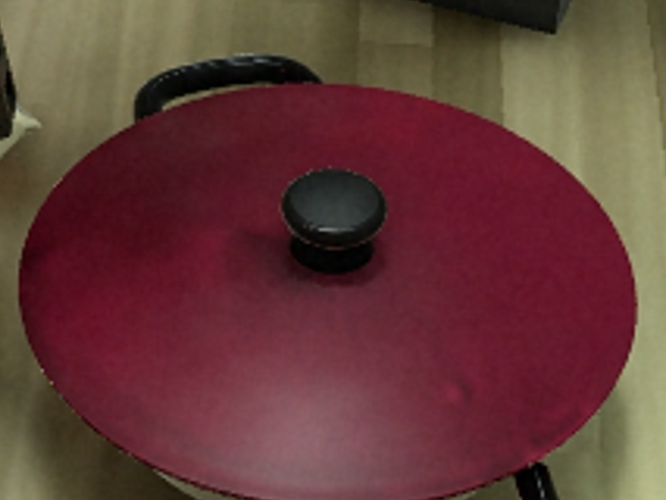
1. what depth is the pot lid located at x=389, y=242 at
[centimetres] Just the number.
87.9
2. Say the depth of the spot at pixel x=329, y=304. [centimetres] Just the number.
85.0
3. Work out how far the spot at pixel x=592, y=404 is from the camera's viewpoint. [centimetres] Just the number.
83.4
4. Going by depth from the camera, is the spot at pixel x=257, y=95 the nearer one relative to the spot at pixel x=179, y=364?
no
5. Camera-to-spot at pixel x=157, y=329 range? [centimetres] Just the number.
84.2
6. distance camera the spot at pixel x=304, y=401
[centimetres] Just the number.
81.6
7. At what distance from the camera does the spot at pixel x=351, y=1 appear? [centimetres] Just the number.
115.2
